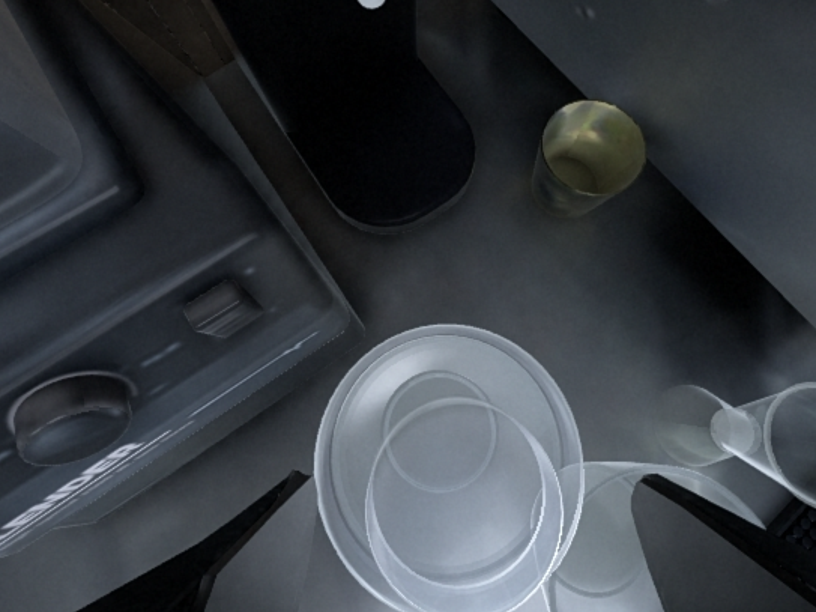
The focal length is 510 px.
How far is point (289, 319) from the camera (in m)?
0.194
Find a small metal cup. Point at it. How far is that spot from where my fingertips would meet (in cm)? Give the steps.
Where the fingertips would meet: pixel (472, 469), depth ≈ 11.7 cm
Small metal cup: pixel (592, 131), depth ≈ 31.0 cm
Forward = object depth − fingertip depth = 31.0 − 11.7 = 19.3 cm
Right of the fingertips ≈ 8.9 cm
Down from the fingertips ≈ -11.6 cm
Straight-line distance = √(forward² + right² + down²) = √(19.3² + 8.9² + (-11.6)²) = 24.2 cm
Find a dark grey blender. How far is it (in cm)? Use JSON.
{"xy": [26, 339], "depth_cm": 15.2}
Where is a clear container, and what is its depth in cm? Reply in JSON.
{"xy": [480, 420], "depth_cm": 11.2}
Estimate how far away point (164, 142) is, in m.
0.167
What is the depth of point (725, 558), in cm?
8.2
